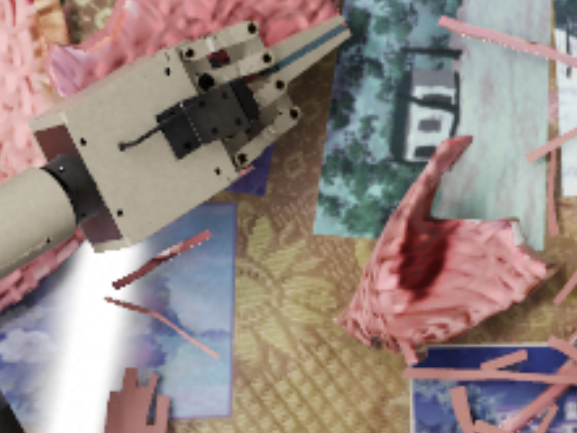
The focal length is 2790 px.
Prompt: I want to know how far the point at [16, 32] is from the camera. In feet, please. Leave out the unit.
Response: 5.3

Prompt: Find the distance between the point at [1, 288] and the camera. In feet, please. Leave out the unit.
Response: 5.3

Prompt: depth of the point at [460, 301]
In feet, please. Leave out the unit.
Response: 5.1

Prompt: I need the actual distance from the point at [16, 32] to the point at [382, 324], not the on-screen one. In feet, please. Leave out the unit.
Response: 0.9

